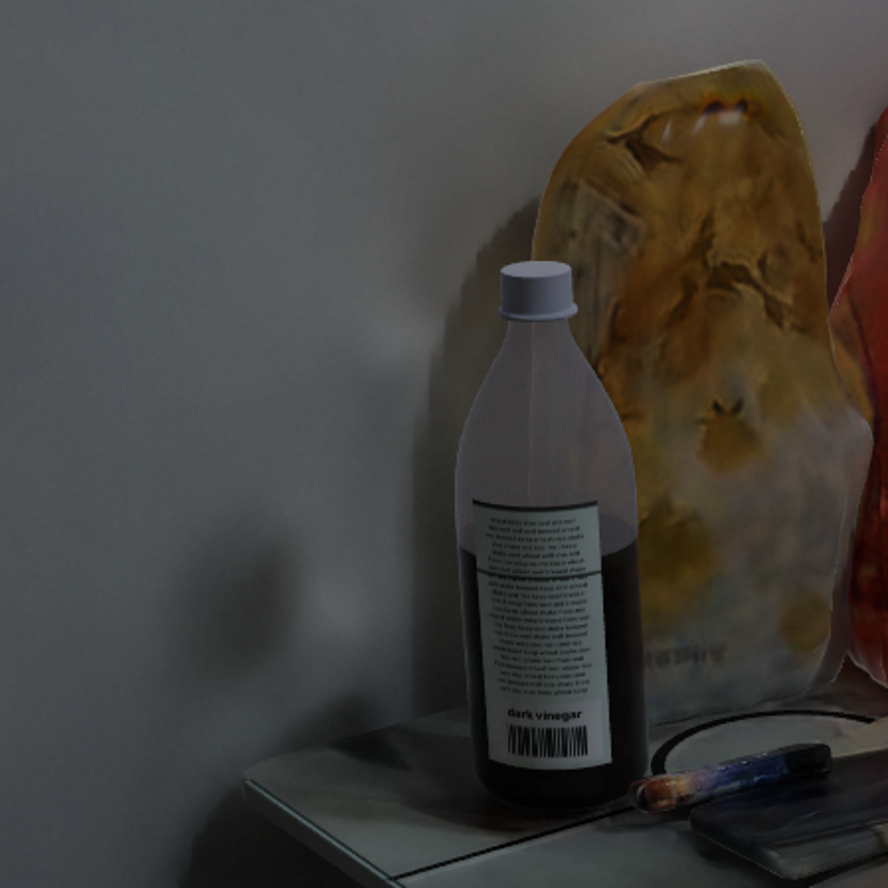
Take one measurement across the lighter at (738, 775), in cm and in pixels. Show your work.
Actual size: about 8.6 cm
Edge pixels: (631, 799), (830, 755)
Size in pixels = sqrt((830 - 631)^2 + (799 - 755)^2) = 204 px
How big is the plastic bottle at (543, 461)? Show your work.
Actual size: about 23.2 cm
Edge pixels: (533, 261), (561, 810)
Size in pixels = sqrt((561 - 533)^2 + (810 - 261)^2) = 550 px
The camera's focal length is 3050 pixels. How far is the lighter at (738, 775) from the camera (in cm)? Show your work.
Depth = focal length * actual size / size in pixels = 3050 * 8.6 / 204 = 128.6 cm
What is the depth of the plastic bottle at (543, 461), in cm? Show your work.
Depth = focal length * actual size / size in pixels = 3050 * 23.2 / 550 = 128.7 cm
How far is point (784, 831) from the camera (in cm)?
122.5
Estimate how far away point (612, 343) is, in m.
1.323
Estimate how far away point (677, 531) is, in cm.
135.3
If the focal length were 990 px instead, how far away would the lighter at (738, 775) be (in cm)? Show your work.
Depth = focal length * actual size / size in pixels = 990 * 8.6 / 204 = 41.7 cm
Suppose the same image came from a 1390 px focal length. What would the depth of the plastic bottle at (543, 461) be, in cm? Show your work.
Depth = focal length * actual size / size in pixels = 1390 * 23.2 / 550 = 58.6 cm
